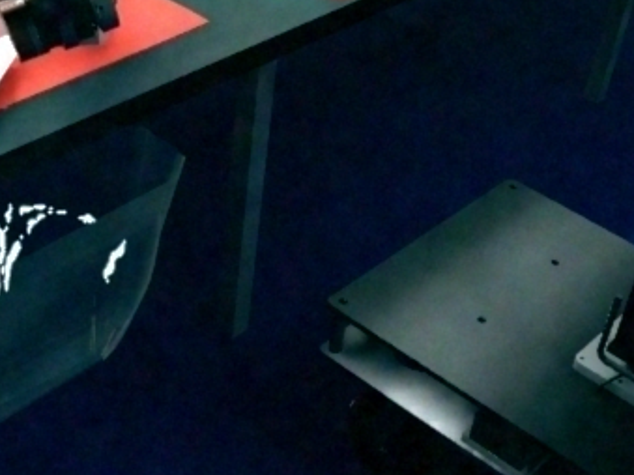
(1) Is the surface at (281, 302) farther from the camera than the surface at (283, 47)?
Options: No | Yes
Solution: Yes
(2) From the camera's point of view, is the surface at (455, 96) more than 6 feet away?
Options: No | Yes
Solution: Yes
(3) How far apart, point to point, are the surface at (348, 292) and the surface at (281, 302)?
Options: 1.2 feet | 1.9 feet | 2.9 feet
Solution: 1.9 feet
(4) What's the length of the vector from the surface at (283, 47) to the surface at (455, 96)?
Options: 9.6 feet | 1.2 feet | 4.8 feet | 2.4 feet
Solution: 4.8 feet
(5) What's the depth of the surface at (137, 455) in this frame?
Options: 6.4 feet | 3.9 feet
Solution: 6.4 feet
